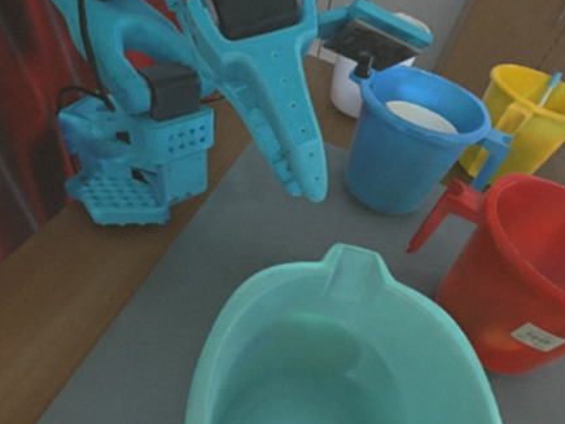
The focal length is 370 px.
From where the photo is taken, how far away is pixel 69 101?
64.2 centimetres

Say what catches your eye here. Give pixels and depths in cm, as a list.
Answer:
- blue mug shaped bin (394, 171): 33.9 cm
- red mug shaped bin (563, 250): 28.8 cm

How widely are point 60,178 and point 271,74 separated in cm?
69.2

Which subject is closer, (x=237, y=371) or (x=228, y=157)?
(x=237, y=371)

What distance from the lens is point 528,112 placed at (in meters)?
0.373

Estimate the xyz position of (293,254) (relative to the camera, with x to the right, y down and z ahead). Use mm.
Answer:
(11, 39, 332)

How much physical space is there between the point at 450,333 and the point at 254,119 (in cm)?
13.8

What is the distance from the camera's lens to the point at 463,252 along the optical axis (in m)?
0.276

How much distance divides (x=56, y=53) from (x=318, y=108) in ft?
1.348

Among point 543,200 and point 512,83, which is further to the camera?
point 512,83

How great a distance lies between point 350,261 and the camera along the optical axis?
0.610 feet

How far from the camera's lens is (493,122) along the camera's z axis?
42.1 centimetres

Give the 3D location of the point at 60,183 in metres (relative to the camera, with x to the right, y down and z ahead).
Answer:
(-0.413, -0.053, 0.709)

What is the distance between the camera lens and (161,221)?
0.314m

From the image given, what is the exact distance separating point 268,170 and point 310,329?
0.753ft

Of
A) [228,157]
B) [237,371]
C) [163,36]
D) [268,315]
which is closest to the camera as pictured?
[268,315]

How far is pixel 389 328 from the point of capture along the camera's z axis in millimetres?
189

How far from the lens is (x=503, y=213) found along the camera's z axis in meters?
0.289
